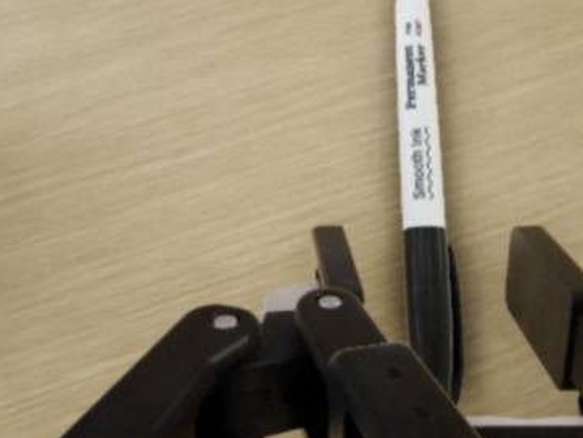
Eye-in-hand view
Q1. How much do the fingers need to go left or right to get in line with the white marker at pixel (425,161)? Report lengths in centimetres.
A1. right: 0.7

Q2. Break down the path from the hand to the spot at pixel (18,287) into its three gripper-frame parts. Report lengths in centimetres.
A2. left: 11.6, down: 2.6, forward: 3.2

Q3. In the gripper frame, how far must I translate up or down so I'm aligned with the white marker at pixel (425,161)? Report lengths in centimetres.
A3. up: 1.3

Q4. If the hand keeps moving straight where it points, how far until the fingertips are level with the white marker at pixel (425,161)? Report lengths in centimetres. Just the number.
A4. 4.0

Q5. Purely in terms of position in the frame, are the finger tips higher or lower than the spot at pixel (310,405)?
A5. higher

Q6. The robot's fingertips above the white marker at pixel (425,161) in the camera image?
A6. no

